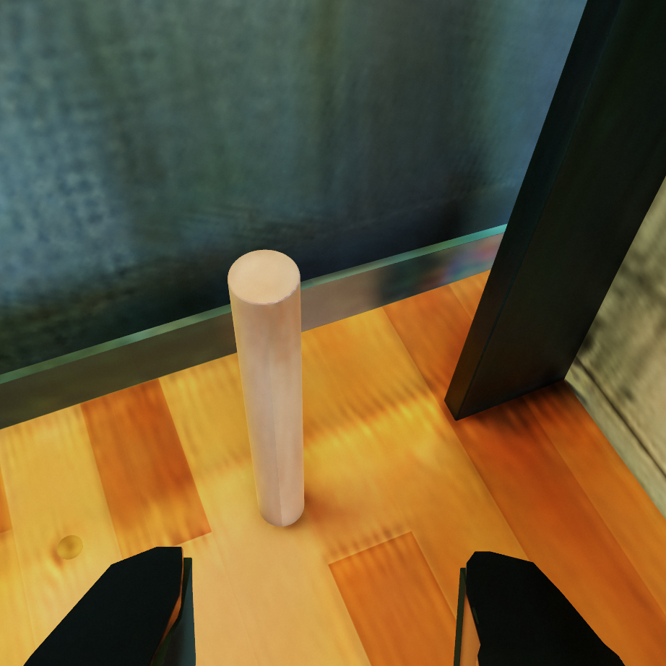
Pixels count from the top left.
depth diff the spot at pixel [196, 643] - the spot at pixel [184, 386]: -2.1 inches
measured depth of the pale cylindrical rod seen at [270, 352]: 6.8 inches
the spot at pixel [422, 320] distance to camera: 12.0 inches
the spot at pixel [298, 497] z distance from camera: 9.5 inches
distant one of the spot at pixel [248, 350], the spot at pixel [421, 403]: the spot at pixel [421, 403]
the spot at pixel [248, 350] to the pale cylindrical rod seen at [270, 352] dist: 0.2 inches
